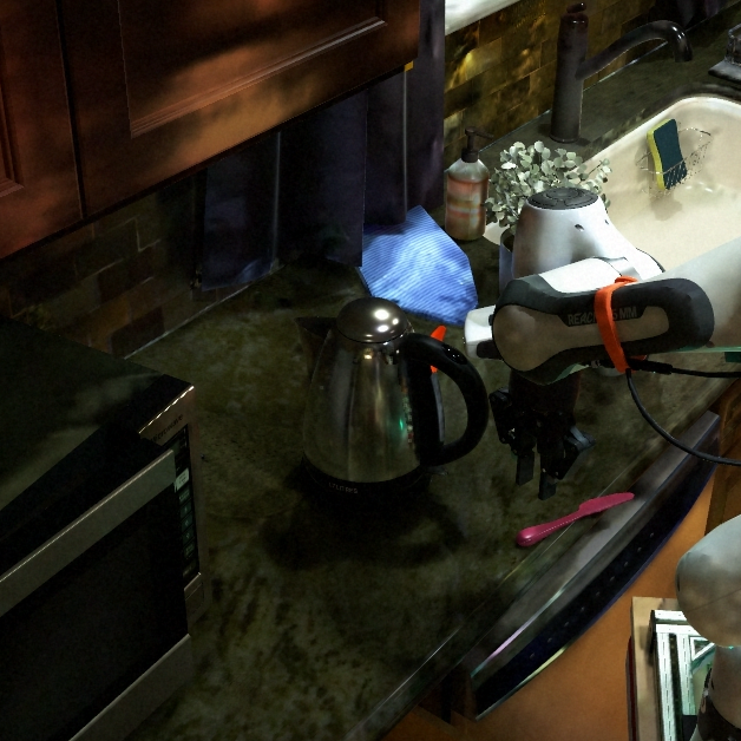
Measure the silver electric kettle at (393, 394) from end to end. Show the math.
Actual size ≈ 23.3 cm
Opposite edges: (387, 299), (400, 493)
Size in pixels = sqrt((400 - 387)^2 + (493 - 299)^2) = 194 px
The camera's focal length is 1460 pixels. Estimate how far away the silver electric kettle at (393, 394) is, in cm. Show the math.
Depth = focal length * actual size / size in pixels = 1460 * 23.3 / 194 = 175.4 cm
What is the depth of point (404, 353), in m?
1.623
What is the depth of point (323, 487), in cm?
170.3
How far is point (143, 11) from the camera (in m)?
1.176
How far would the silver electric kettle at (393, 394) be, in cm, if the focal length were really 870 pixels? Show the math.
Depth = focal length * actual size / size in pixels = 870 * 23.3 / 194 = 104.5 cm
